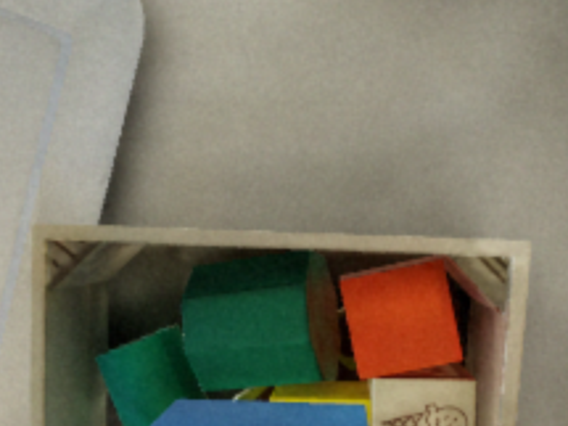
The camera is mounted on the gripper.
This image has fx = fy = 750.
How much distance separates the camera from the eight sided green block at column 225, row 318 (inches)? Its depth is about 8.4 inches.
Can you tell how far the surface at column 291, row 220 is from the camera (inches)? Roughly 10.2 inches from the viewpoint.
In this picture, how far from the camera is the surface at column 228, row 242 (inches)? About 7.8 inches.
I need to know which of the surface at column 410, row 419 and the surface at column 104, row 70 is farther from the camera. I'd go with the surface at column 104, row 70.
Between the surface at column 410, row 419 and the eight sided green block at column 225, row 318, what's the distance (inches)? Looks like 2.4 inches.
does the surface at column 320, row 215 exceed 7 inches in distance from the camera Yes.
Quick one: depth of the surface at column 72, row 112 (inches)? Its depth is about 9.5 inches.
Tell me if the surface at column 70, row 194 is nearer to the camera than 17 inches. Yes.
